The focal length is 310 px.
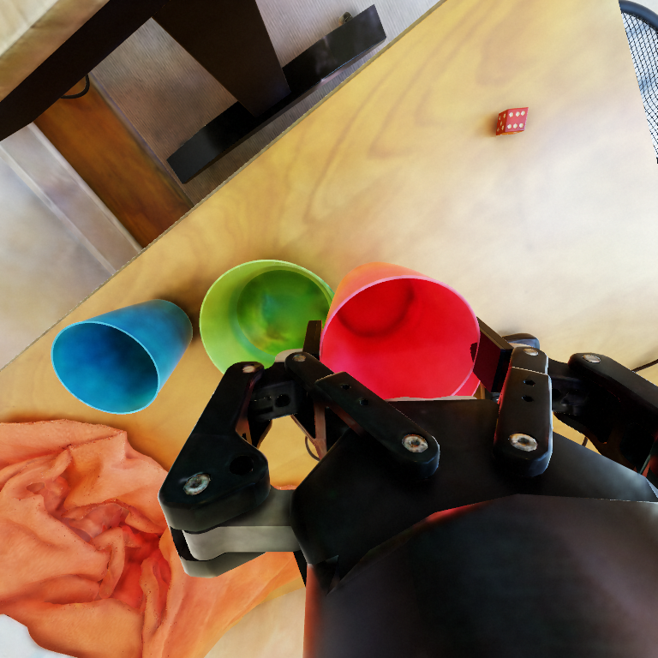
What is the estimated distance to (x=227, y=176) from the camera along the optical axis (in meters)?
0.935

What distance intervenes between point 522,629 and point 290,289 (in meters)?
0.265

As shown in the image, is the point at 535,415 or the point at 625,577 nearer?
the point at 625,577

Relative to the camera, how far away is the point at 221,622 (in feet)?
1.139

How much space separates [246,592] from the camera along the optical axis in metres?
0.369

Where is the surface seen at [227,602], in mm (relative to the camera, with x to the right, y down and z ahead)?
(-115, 309, 350)

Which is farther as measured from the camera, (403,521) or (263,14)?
(263,14)

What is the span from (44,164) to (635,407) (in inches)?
49.84

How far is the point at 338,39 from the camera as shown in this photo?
2.317ft

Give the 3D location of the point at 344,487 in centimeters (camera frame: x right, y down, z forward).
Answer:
(0.4, 3.6, 7.0)

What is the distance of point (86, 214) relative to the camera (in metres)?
0.903

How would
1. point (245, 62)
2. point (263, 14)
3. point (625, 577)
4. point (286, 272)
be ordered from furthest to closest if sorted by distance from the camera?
point (263, 14)
point (245, 62)
point (286, 272)
point (625, 577)

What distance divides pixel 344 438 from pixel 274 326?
0.723ft

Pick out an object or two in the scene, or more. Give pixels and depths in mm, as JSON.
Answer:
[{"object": "red die", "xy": [505, 121], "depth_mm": 217}, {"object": "blue cup", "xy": [110, 367], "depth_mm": 264}]

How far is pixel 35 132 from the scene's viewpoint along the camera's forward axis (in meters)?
0.890

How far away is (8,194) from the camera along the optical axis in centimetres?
73.5

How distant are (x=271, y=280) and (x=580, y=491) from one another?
249 millimetres

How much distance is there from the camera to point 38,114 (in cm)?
33.3
